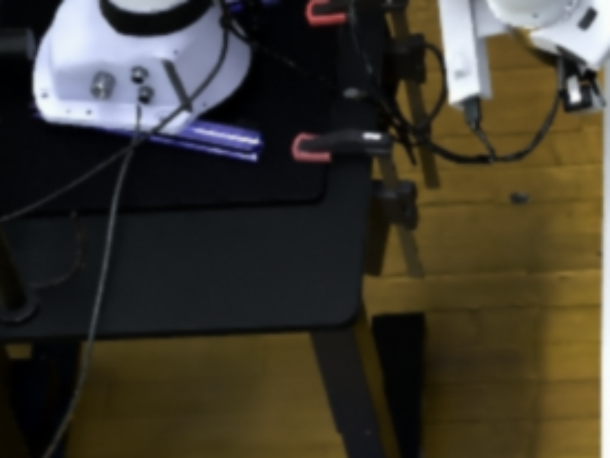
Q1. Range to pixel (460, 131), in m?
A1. 4.40 m

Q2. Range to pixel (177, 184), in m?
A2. 3.29 m

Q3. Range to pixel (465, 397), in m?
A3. 4.12 m

